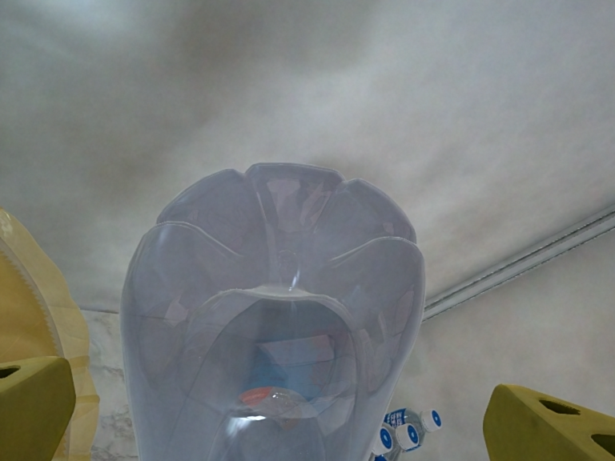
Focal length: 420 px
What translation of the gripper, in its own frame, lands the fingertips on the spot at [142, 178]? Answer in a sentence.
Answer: Measured from the fingertips in the end effector's frame, the spot at [142, 178] lies 0.139 m left, 0.049 m down and 0.279 m forward.
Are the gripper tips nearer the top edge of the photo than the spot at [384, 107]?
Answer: No.
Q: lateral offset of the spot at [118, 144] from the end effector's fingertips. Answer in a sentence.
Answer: The left-right offset of the spot at [118, 144] with respect to the end effector is 0.143 m left.
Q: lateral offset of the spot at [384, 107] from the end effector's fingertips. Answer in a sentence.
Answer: The left-right offset of the spot at [384, 107] with respect to the end effector is 0.071 m right.
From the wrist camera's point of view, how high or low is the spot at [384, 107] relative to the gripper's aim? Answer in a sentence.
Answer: In gripper coordinates, the vertical delta from the gripper's pointing axis to the spot at [384, 107] is 0.006 m up.
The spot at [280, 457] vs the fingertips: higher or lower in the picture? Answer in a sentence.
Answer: The spot at [280, 457] is lower in the picture.
